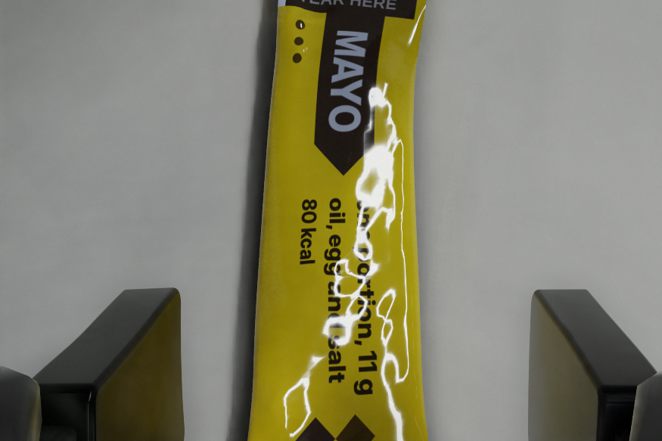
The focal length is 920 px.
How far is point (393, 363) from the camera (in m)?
0.151
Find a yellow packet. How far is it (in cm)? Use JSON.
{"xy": [342, 379], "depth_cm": 14.9}
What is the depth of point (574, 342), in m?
0.094
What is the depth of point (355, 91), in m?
0.170
